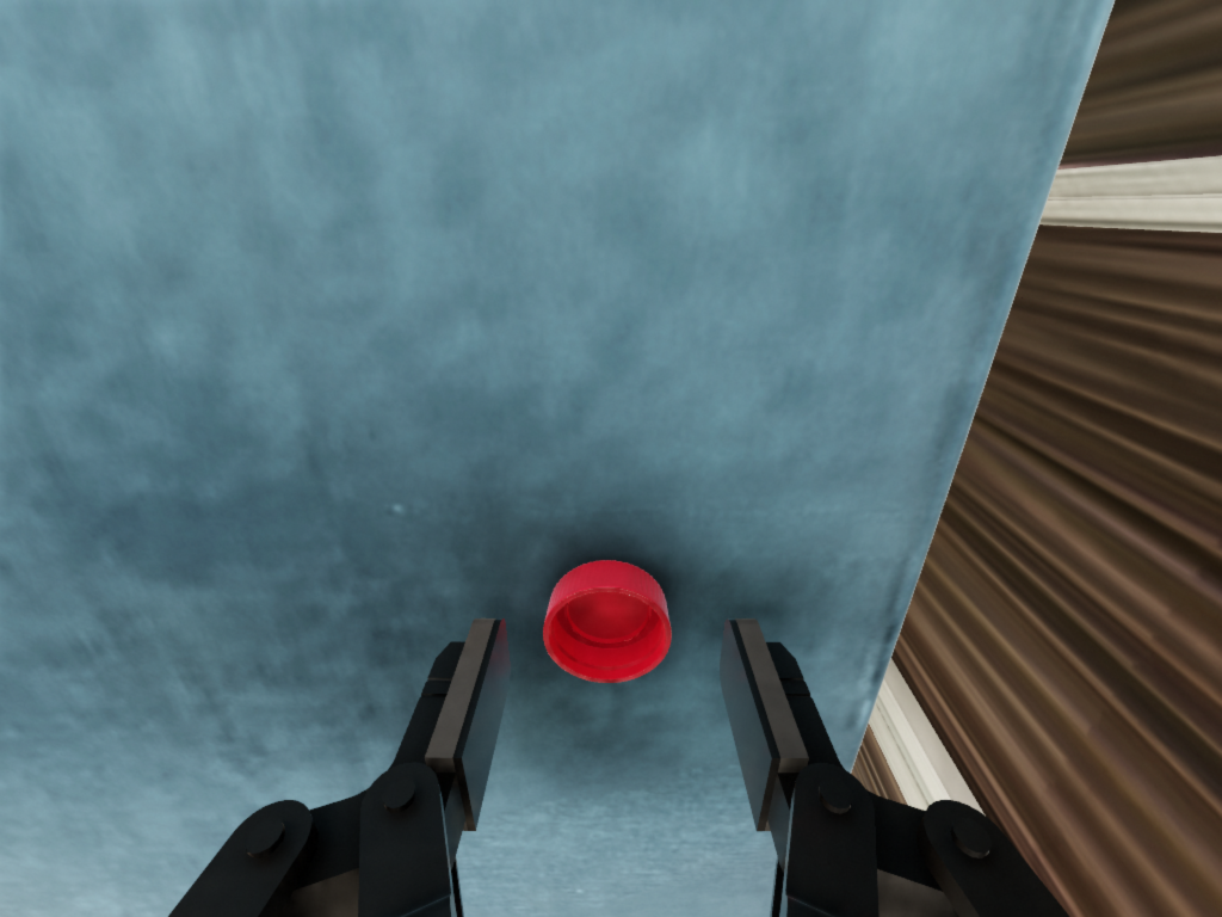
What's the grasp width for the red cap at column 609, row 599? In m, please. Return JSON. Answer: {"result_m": 0.03}
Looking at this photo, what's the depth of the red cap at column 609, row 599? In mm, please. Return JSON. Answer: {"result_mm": 139}
